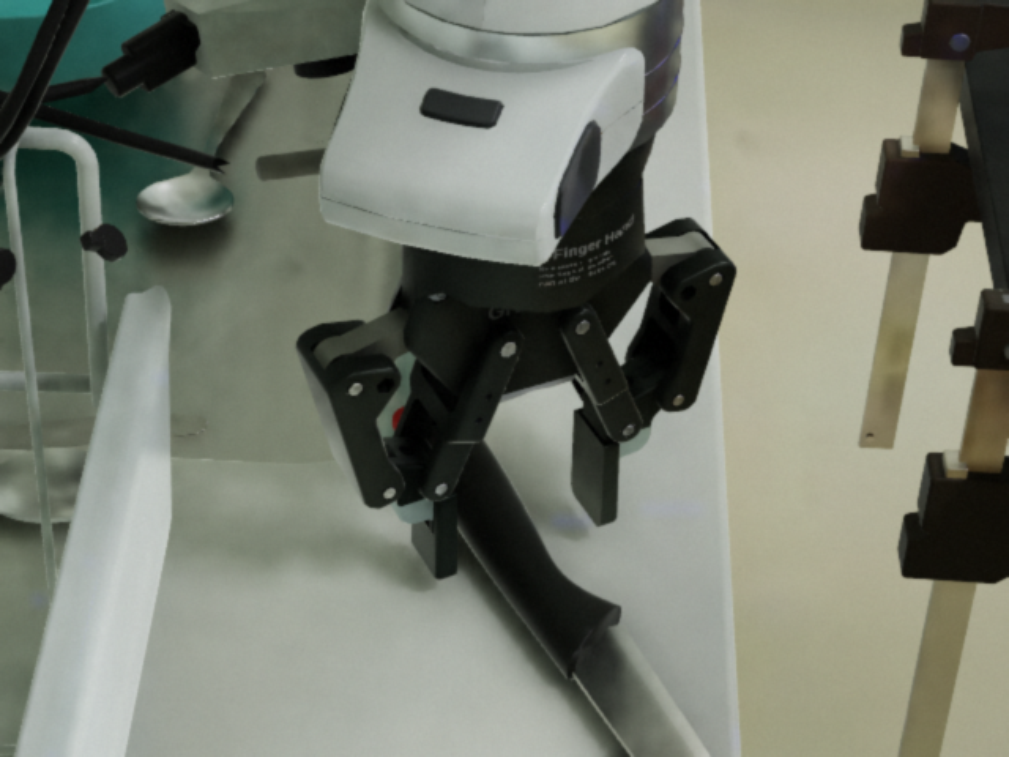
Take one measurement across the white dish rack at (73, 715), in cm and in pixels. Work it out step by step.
True size ~ 4.2 cm
Opposite edges: (31, 441), (169, 441)
Size in pixels = 169 - 31 = 138 px
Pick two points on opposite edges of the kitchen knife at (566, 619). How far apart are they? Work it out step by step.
True size ~ 2.4 cm
Opposite edges: (539, 640), (597, 596)
Size in pixels = sqrt((597 - 539)**2 + (640 - 596)**2) = 73 px
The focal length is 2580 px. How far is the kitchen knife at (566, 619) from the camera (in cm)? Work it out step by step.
Depth = focal length * true size / size in pixels = 2580 * 2.4 / 73 = 84.8 cm
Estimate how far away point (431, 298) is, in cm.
77.5
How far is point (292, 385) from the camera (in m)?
1.14
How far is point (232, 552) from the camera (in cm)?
86.0
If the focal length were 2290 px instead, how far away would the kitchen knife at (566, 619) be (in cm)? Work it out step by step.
Depth = focal length * true size / size in pixels = 2290 * 2.4 / 73 = 75.3 cm
